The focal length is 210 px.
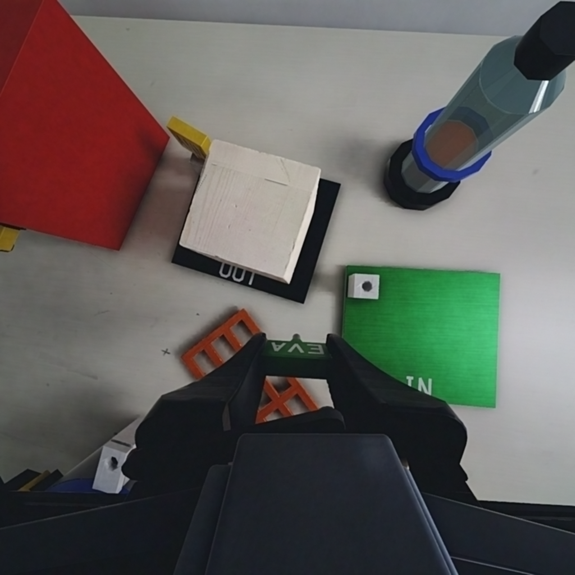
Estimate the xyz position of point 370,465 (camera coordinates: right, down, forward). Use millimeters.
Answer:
(10, 22, 27)

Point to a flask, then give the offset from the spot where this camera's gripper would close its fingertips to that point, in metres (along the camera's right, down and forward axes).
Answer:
[464, 148], offset (0.120, -0.131, 0.025)

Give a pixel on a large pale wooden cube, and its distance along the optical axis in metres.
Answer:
[231,201], 0.147 metres

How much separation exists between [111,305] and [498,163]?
17.60 inches

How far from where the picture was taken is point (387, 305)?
215mm

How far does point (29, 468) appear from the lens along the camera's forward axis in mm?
240

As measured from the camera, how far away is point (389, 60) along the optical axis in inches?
9.09

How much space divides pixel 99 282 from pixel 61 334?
0.245ft

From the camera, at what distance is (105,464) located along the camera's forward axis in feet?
0.490

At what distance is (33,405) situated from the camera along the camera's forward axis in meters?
0.242

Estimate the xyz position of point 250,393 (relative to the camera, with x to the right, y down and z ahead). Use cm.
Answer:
(-1.5, 4.2, 8.4)

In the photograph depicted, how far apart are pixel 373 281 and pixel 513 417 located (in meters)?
0.203

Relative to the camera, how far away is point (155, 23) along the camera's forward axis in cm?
24.8

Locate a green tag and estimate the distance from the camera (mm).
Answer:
(282, 363), 102 mm

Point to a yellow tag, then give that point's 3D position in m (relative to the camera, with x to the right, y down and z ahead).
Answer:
(199,146), at (-0.074, -0.117, 0.177)

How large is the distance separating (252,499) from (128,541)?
26 millimetres

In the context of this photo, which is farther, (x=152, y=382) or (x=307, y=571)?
(x=152, y=382)

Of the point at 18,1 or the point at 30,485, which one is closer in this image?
the point at 18,1

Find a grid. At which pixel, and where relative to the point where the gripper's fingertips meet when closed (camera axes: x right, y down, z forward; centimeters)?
(231, 339), offset (-6.3, 2.0, 9.6)

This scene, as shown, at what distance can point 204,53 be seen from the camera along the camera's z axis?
0.243 metres

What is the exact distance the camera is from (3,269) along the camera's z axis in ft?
0.817

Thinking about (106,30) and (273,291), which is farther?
(106,30)
